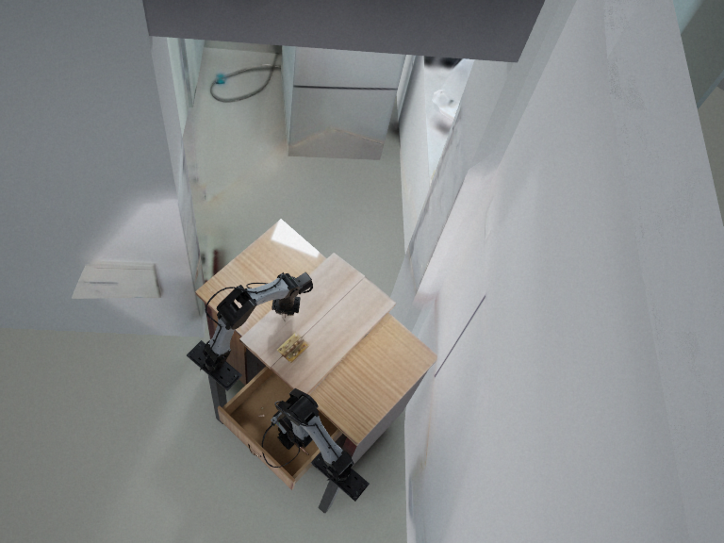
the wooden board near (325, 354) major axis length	0.54 m
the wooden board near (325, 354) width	0.17 m
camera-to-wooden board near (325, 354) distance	2.93 m
